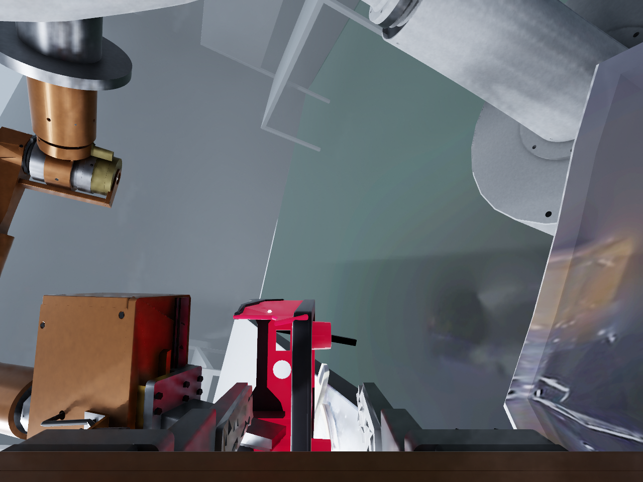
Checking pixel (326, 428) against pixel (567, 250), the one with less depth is pixel (567, 250).
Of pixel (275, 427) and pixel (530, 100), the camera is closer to pixel (275, 427).
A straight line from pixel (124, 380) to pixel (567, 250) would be 331 mm long.
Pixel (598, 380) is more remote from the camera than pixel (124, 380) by 102 mm.
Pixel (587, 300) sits 271 mm from the camera.
